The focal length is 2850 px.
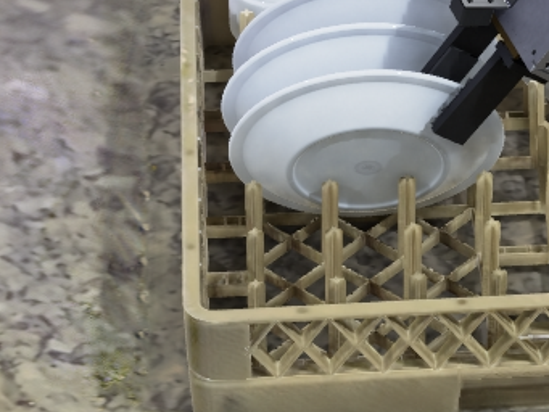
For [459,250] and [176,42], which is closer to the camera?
[459,250]

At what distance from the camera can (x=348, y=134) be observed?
2046 mm

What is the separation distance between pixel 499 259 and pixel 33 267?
0.357m

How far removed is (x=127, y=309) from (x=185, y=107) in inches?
6.27

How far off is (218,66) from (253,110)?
0.341 meters

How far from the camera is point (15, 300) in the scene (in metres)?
2.155

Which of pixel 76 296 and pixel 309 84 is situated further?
pixel 76 296

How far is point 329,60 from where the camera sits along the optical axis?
2070 mm

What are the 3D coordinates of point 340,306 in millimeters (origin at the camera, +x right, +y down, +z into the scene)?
(46, 69, 1967)

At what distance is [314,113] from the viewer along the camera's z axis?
6.671 feet

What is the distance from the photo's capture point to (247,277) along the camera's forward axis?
2135 millimetres

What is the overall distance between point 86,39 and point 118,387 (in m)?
0.443

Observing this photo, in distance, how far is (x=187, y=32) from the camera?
2.233 m

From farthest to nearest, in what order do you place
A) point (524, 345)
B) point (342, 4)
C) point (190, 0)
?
point (190, 0) > point (342, 4) > point (524, 345)

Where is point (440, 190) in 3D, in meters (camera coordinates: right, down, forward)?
(0.124, -0.011, 2.128)

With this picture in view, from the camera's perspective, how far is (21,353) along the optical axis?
210.7 centimetres

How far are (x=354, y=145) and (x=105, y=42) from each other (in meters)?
0.418

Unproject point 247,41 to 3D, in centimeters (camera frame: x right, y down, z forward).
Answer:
(-2.1, -12.5, 215.6)

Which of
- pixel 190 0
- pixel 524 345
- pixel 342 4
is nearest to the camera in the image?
pixel 524 345

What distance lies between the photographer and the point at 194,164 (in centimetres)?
210.0

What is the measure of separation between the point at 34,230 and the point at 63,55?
0.234 m

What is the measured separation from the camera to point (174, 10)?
2.448m

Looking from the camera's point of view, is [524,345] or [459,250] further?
[459,250]
